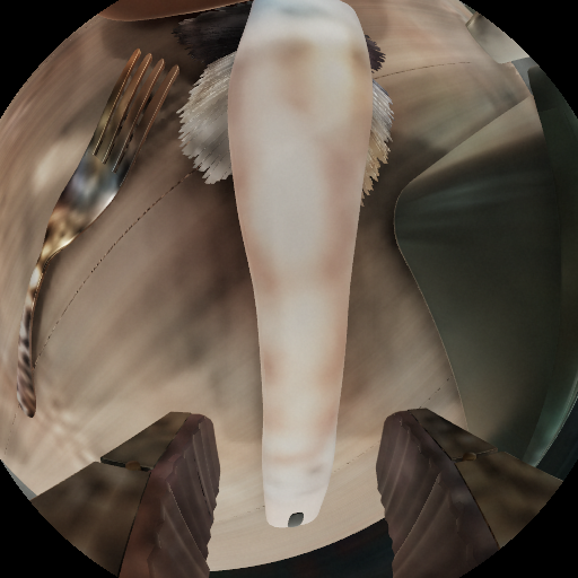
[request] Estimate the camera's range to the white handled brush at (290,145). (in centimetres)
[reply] 3.5 cm
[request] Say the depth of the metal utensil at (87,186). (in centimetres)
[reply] 5.5 cm
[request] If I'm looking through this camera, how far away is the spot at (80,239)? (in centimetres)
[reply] 6.0 cm
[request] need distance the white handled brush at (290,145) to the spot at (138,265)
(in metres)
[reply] 0.063 m
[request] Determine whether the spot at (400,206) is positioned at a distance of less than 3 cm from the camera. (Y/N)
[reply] N
